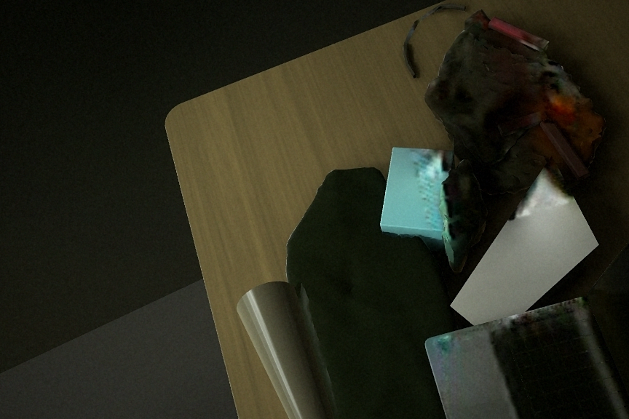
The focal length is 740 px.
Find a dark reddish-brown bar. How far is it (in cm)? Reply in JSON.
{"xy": [582, 172], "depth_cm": 115.3}
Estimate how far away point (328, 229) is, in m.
1.19
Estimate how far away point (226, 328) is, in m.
1.22
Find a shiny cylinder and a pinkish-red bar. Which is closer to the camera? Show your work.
Shiny cylinder: pixel (296, 365), depth ≈ 105.8 cm
Pinkish-red bar: pixel (518, 32), depth ≈ 130.7 cm
Compare the depths: 105.8 < 130.7
Closer to the camera: shiny cylinder
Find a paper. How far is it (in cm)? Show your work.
Location: (514, 254)
Edge pixels: (499, 232), (564, 275)
Size in pixels = √((564 − 499)² + (275 − 232)²) = 78 px
Actual size ≈ 11.2 cm
Distance from the camera = focal length × actual size ÷ size in pixels = 740 × 11.2 ÷ 78 = 106.3 cm
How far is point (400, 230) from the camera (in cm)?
116.3
